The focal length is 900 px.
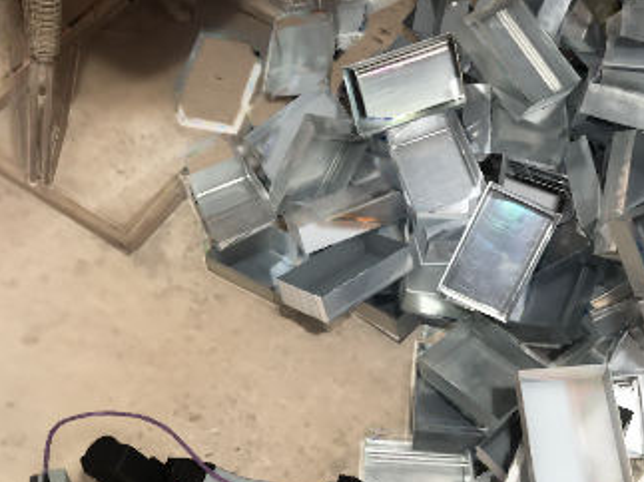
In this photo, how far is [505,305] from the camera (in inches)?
61.10

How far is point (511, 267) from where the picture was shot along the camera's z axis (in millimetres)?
1545

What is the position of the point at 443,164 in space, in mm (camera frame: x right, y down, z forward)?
(222, -140, 1647)

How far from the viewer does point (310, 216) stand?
5.408 ft

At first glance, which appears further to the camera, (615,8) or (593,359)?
(593,359)

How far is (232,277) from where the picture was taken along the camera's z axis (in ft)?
5.67

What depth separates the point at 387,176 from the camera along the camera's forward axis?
72.34 inches

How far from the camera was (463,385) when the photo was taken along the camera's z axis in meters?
1.53

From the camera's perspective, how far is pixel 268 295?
1.70 metres

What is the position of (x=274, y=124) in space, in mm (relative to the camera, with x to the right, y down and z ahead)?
(-97, -237, 1841)

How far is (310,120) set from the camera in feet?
5.47

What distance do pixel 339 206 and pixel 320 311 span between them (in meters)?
0.25

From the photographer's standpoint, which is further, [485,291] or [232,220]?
[232,220]

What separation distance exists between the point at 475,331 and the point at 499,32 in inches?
21.39

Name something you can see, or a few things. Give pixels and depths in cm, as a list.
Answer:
- metal frame stand (48, 48): 164.2 cm

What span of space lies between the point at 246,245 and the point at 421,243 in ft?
1.16

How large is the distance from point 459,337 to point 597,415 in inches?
13.80
